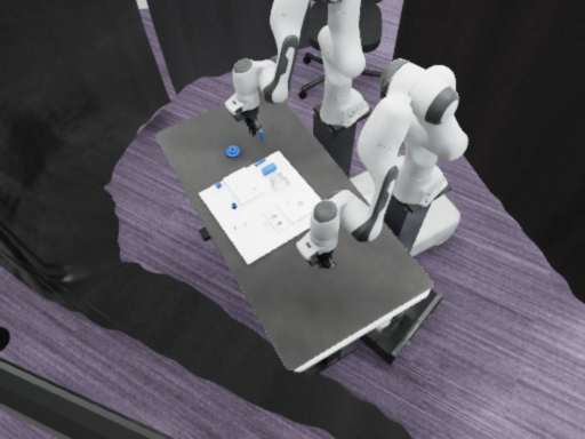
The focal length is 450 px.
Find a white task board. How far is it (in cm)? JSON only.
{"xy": [267, 202], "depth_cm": 176.3}
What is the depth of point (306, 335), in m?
1.487
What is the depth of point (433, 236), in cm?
228.9
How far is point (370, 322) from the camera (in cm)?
150.5
